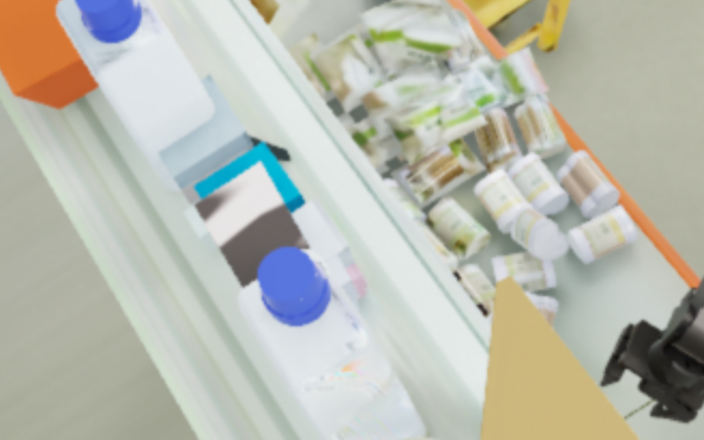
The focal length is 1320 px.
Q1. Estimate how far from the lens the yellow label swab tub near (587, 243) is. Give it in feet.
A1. 5.7ft

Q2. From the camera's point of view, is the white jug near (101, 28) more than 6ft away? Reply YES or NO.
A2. NO

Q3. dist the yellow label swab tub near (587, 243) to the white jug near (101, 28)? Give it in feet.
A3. 2.4ft

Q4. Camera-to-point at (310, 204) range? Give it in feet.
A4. 4.4ft

